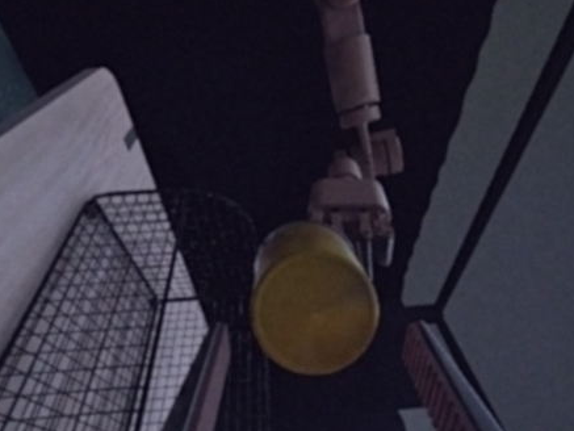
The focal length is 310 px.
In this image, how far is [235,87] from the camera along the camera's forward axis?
121.1cm

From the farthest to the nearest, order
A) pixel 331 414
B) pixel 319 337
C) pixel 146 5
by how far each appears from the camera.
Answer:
1. pixel 331 414
2. pixel 146 5
3. pixel 319 337

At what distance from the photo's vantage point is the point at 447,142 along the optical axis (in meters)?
1.428

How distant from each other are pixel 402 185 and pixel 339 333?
1514 millimetres

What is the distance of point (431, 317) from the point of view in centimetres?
164.0

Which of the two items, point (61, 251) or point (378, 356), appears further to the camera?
point (378, 356)

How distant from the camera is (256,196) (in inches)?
59.88

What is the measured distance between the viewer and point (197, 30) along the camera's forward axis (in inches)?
43.37

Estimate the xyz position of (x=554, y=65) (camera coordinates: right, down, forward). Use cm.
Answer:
(77.2, -42.7, 91.8)

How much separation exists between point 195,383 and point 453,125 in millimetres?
1529

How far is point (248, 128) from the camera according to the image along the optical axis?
1310 mm

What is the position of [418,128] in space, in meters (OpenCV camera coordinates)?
(0.568, -0.367, 1.358)

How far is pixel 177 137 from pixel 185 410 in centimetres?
134.1

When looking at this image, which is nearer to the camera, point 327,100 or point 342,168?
point 342,168

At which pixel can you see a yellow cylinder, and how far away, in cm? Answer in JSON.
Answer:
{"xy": [311, 334], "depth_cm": 14.2}

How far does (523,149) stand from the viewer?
107.6 centimetres

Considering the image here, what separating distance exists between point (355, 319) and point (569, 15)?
119.1 cm

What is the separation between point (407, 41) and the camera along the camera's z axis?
115.8 centimetres
